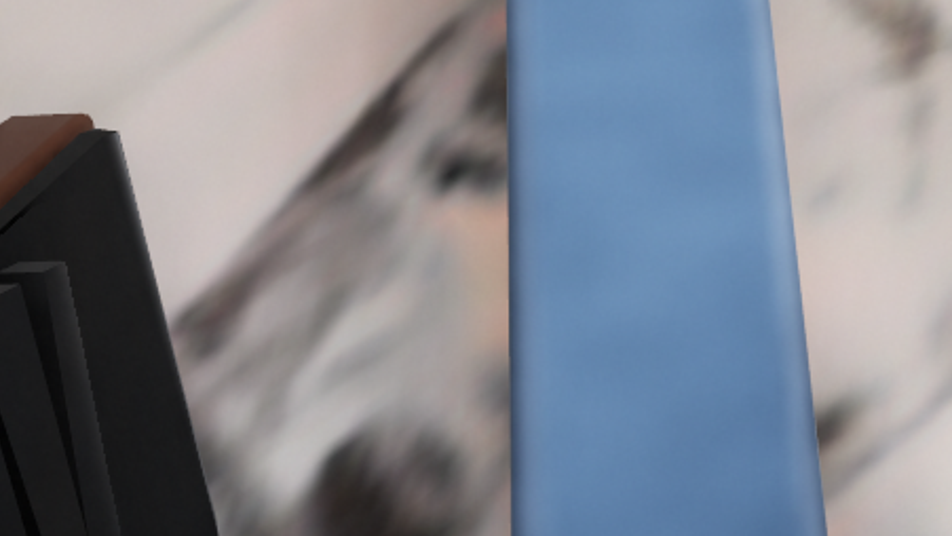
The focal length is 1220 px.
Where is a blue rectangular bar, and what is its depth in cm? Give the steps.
Pixel: (630, 184)
Edges: (508, 333), (806, 329)
Size in the image = sqrt((806 - 508)**2 + (333 - 329)**2) = 298 px
Physical size ~ 1.6 cm
Depth = focal length * physical size / size in the image = 1220 * 1.6 / 298 = 6.6 cm
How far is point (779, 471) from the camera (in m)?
0.063
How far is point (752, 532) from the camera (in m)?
0.062
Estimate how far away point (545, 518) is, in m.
0.062
